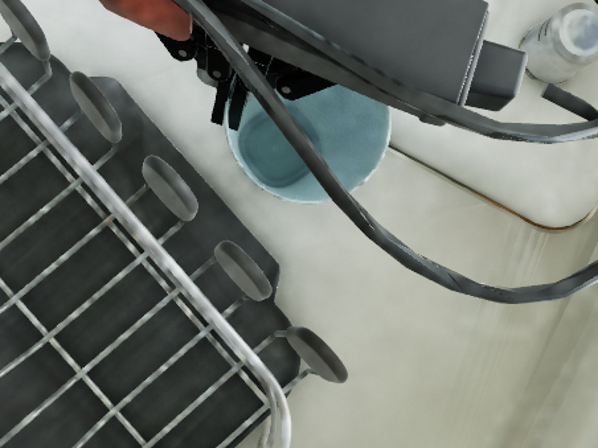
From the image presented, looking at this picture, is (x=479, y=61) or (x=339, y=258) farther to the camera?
(x=339, y=258)

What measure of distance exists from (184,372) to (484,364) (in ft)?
0.698

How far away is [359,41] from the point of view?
233 millimetres

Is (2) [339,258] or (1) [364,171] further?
(2) [339,258]

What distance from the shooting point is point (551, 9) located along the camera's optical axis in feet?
1.863

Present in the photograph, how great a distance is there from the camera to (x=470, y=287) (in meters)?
0.255

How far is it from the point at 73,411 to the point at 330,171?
33.7 centimetres

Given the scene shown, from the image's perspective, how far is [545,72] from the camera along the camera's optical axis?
1.789 ft

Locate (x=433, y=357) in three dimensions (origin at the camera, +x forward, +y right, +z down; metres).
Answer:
(0.557, 0.095, 0.095)

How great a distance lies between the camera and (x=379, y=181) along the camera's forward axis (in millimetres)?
558

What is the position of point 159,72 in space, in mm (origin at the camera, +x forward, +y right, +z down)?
(545, -97, -106)

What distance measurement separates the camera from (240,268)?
0.410 metres

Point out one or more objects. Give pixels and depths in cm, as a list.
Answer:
- dish rack (110, 128): 41.6 cm

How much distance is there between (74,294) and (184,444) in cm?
12.2

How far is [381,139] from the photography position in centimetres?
42.7

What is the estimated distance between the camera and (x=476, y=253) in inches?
22.17

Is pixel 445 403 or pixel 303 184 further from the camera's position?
pixel 445 403

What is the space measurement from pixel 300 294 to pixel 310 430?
0.311 ft
